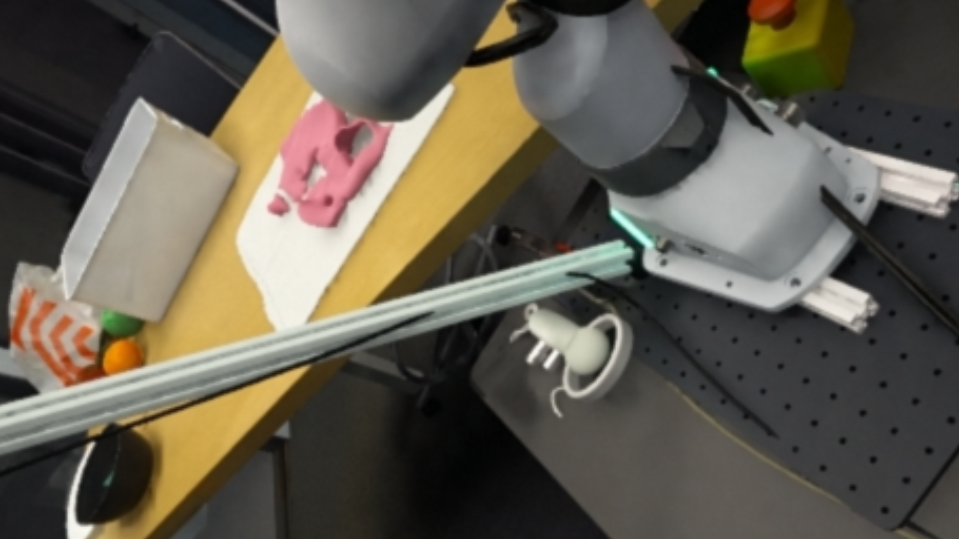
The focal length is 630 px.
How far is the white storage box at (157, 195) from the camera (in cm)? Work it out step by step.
True span ≈ 38.2 cm
Edge pixels: (102, 307), (191, 128)
Span in pixels = sqrt((191 - 102)^2 + (307 - 128)^2) = 200 px
Depth = focal length * true span / span in pixels = 630 * 38.2 / 200 = 120.3 cm
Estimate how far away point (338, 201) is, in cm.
86.7
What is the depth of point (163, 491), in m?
1.010
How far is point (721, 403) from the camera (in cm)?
55.8
